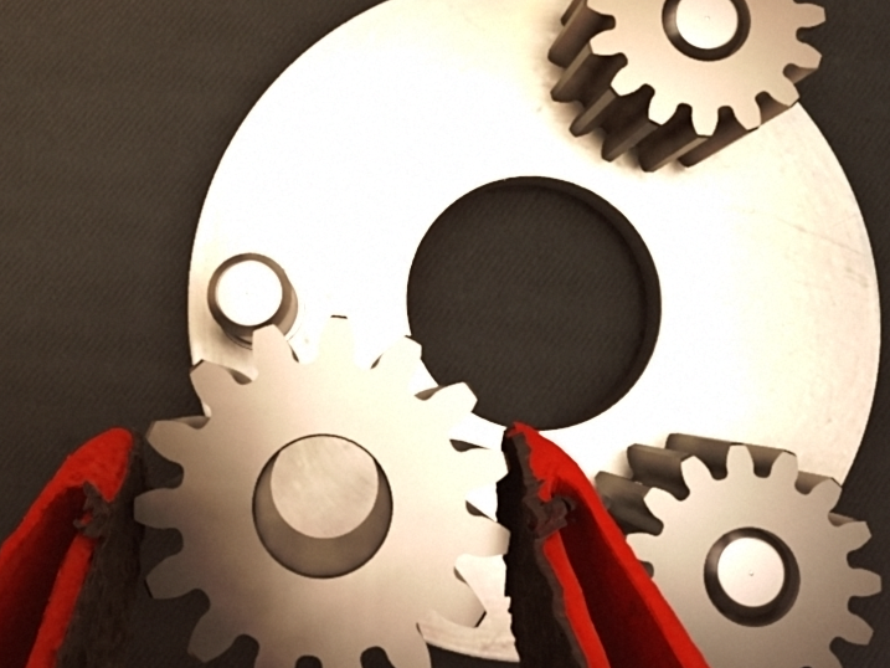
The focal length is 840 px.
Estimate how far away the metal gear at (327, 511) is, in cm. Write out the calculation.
Real size ≈ 3.8 cm
Edges: (132, 518), (475, 506)
Size in the image = √((475 - 132)² + (518 - 506)²) = 343 px
Depth = focal length × real size / size in the image = 840 × 3.8 / 343 = 9.3 cm
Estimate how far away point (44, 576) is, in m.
0.090
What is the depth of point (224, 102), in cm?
17.8
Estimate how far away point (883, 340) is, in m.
0.173
